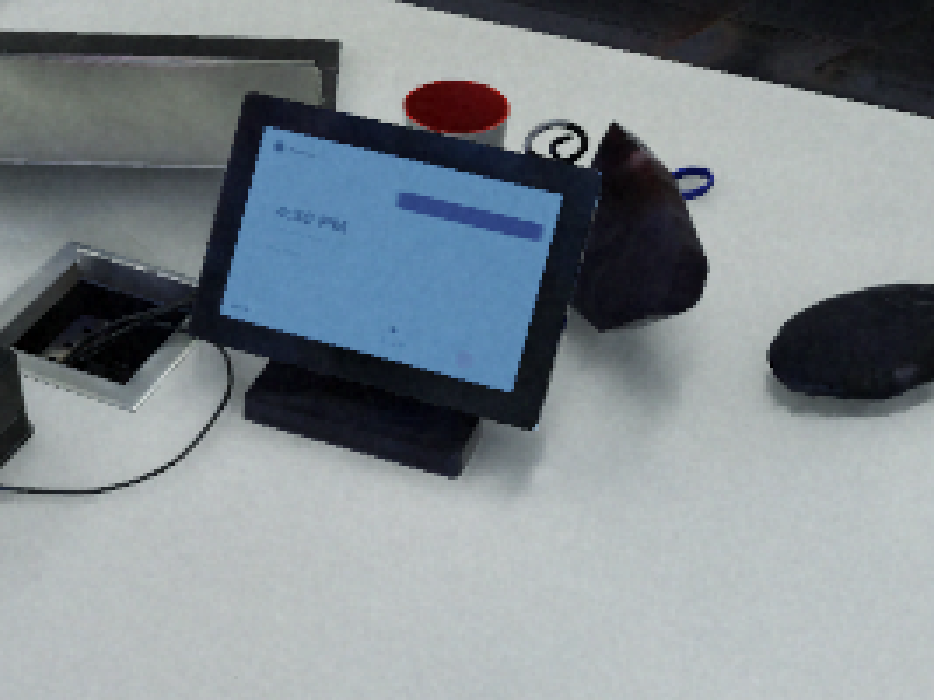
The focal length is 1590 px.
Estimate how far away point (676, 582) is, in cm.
102.9
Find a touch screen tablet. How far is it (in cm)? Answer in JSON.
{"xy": [341, 274], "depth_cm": 109.9}
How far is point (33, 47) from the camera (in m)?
1.531
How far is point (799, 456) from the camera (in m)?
1.124
